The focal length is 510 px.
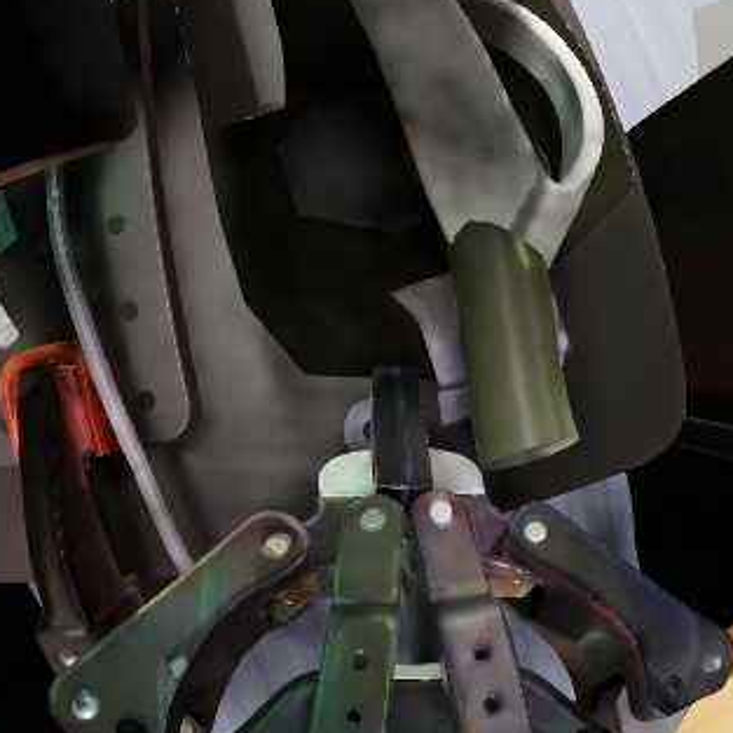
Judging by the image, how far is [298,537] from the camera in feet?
0.299

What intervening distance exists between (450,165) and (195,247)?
3.07 inches

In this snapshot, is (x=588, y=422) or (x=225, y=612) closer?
(x=225, y=612)

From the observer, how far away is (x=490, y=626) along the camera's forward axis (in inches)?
2.96

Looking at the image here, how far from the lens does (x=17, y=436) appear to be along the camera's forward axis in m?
0.114

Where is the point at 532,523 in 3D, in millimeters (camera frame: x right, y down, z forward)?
(32, 31, 93)

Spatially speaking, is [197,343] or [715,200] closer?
[197,343]

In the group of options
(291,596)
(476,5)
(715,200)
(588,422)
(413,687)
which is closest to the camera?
(413,687)

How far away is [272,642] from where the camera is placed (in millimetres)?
1009

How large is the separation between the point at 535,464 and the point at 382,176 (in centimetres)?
9.8

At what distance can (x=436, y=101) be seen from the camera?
104mm

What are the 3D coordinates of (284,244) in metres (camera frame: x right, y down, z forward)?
(-0.023, -0.034, 0.137)

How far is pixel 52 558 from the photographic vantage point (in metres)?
0.104

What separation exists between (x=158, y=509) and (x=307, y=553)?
0.053 m

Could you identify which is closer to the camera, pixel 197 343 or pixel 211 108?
pixel 211 108

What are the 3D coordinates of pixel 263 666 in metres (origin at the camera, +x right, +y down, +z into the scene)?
(-0.224, 0.691, 1.010)

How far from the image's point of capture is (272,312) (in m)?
0.137

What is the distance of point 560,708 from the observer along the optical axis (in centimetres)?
6.9

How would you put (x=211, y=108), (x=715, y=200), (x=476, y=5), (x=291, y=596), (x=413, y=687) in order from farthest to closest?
(x=715, y=200) > (x=476, y=5) > (x=291, y=596) > (x=413, y=687) > (x=211, y=108)

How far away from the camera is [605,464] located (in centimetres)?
14.9

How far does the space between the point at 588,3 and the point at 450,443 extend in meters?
1.370

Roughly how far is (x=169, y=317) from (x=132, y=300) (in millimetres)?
12

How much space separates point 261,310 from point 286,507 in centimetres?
5.8
